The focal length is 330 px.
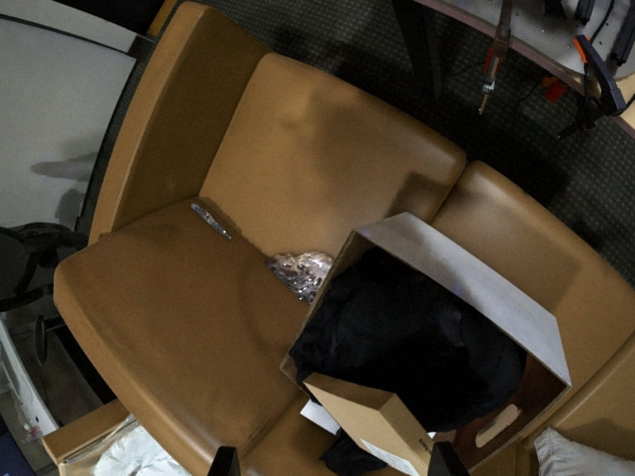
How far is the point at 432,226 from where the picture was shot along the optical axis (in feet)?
2.233

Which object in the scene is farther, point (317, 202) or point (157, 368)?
point (317, 202)

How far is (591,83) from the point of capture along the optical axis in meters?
0.291

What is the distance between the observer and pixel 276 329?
26.40 inches

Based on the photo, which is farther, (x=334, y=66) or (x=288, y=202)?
(x=334, y=66)

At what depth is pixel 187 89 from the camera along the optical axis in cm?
65.4

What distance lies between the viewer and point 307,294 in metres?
0.754

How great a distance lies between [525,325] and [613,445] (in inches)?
26.33

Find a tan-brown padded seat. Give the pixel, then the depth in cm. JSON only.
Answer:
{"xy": [323, 180], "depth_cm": 73.1}

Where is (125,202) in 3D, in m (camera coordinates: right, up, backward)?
(-0.468, 0.086, -0.701)

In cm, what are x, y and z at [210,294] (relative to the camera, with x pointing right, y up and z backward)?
(-22.9, -12.1, -67.0)

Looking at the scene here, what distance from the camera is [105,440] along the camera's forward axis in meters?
0.593

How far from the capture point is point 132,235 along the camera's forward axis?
70.7 cm

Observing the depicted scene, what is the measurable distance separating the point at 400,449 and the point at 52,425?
1.755m

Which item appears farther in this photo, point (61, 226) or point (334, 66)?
point (61, 226)

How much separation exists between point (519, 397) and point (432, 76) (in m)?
0.813

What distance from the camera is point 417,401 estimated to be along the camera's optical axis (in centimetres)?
38.9

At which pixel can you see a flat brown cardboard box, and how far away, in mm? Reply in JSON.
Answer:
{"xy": [347, 404], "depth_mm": 344}

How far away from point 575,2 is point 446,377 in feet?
1.832
